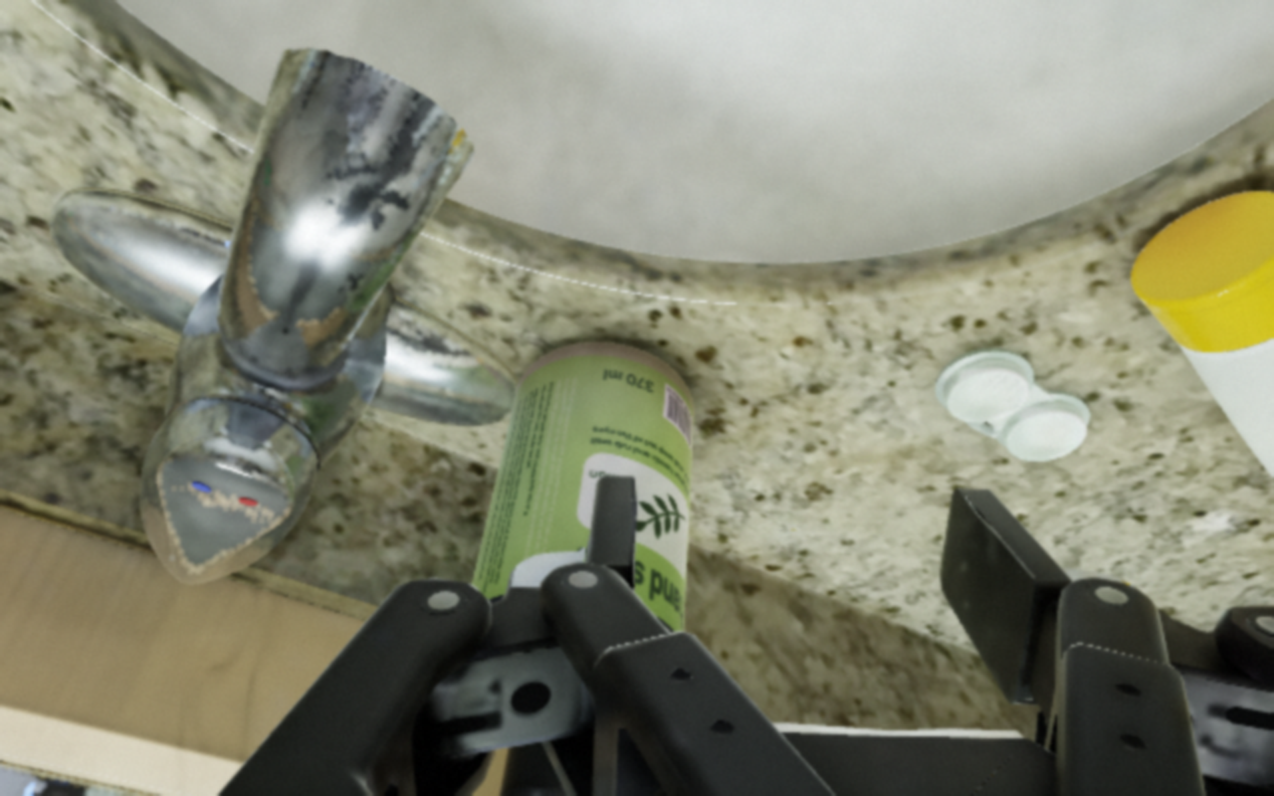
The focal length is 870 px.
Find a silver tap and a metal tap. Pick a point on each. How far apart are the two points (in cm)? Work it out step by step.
Silver tap: at (219, 524), depth ≈ 17.6 cm
Metal tap: at (327, 188), depth ≈ 17.6 cm
Difference in the image plane ≈ 7.1 cm
Depth difference = 17.6 - 17.6 = 0.0 cm
Distance = √(difference in the image plane² + depth difference²) = √(7.1² + 0.0²) = 7.1 cm
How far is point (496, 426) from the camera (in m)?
0.349
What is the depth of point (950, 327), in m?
0.291
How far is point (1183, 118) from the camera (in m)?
0.274
